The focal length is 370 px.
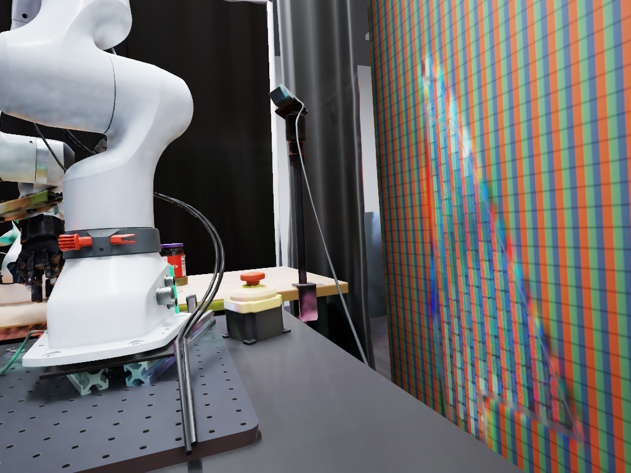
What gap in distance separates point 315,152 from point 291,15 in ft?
1.77

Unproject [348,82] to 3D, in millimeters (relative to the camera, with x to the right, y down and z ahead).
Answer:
(90, -417, 1015)

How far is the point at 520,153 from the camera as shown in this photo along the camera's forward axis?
74.4 centimetres

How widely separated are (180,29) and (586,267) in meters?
1.76

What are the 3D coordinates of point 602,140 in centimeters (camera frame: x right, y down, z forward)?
(46.3, -15.6, 60.3)

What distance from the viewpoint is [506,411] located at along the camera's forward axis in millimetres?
826

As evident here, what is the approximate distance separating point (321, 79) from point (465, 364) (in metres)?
0.91

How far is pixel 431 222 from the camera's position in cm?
101.5

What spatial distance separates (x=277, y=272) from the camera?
135.7 centimetres

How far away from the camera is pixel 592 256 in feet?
2.07

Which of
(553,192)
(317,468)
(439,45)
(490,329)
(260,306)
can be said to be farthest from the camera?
(439,45)

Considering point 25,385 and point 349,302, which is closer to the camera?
point 25,385

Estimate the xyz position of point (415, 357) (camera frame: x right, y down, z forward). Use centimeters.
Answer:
(30.4, 36.7, 113.4)

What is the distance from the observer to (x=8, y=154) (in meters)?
0.72

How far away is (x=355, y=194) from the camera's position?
1.02 metres

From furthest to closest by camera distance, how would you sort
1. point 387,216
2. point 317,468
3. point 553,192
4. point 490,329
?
1. point 387,216
2. point 490,329
3. point 553,192
4. point 317,468

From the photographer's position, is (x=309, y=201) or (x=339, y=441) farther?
(x=309, y=201)

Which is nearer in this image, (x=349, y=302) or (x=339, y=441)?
(x=339, y=441)

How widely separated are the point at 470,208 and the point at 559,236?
0.726 feet

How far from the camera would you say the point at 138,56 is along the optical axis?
5.373ft

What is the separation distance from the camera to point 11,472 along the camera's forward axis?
0.26 m

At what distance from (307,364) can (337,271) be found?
0.68m

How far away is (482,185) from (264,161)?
1.15 metres
